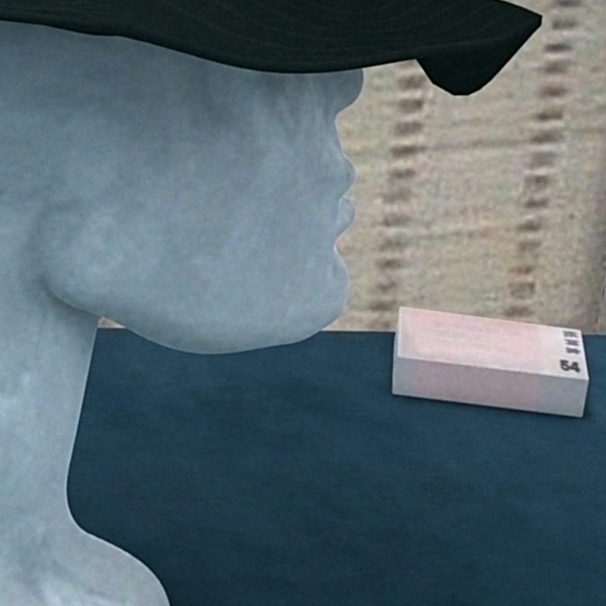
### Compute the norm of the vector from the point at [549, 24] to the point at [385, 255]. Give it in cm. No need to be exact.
13

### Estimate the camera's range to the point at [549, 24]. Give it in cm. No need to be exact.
106

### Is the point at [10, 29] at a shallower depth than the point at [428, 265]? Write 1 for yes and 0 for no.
1

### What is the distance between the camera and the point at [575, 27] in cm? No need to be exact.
106

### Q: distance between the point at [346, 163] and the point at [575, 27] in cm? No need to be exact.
42

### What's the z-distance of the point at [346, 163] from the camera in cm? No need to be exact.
67

